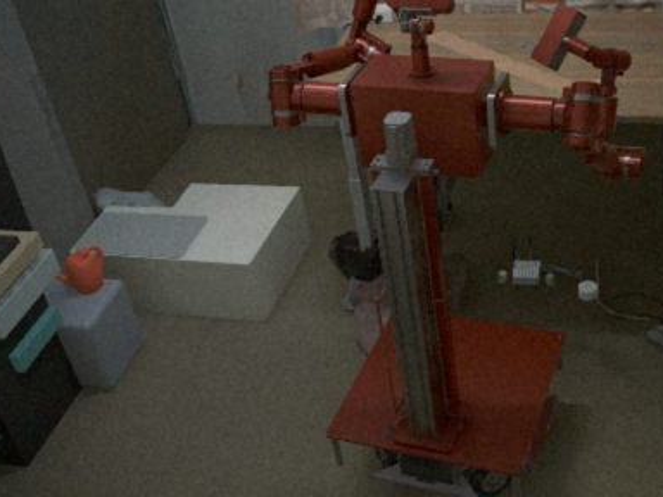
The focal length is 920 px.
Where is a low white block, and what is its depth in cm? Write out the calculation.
Location: (166, 252)
Edges: (74, 246), (303, 255)
Size in pixels = sqrt((303 - 74)^2 + (255 - 246)^2) = 229 px
Physical size ≈ 86.0 cm
Depth = focal length * physical size / size in pixels = 920 * 86.0 / 229 = 345.5 cm
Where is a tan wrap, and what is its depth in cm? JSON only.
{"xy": [546, 78], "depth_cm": 289.3}
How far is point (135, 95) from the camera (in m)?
4.175
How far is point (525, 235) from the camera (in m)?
3.708
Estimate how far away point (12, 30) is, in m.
3.205
